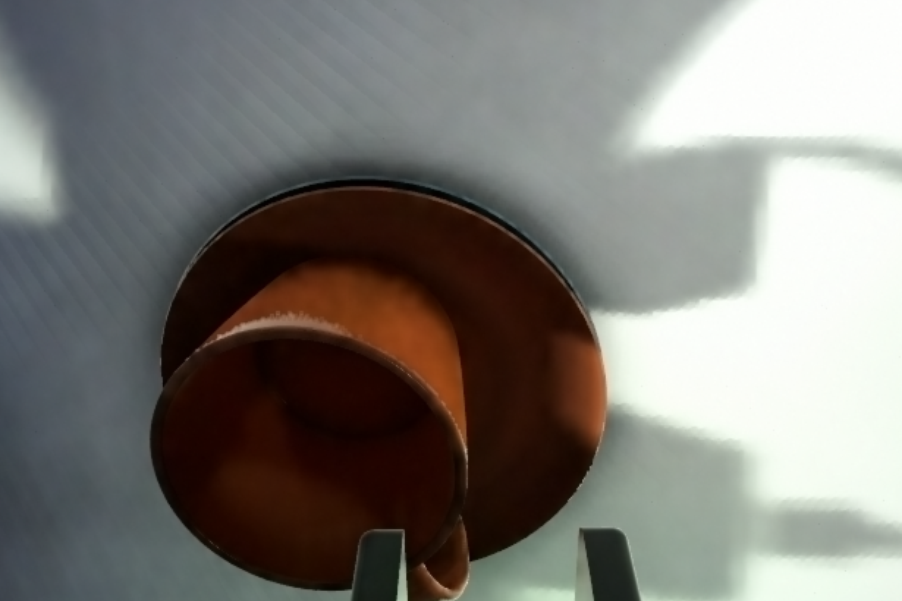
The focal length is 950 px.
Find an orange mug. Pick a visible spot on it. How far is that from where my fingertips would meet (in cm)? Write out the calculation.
Where the fingertips would meet: pixel (492, 578), depth: about 14.1 cm
Orange mug: pixel (320, 348), depth: about 20.6 cm
Forward = object depth - fingertip depth = 20.6 - 14.1 = 6.5 cm
Right of the fingertips: about -3.5 cm
Down from the fingertips: about -2.6 cm
Straight-line distance = sqrt(forward^2 + right^2 + down^2) = sqrt(6.5^2 + (-3.5)^2 + (-2.6)^2) = 7.8 cm
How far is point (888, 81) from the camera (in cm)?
18.2
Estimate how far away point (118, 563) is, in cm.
25.2
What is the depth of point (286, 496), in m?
0.20
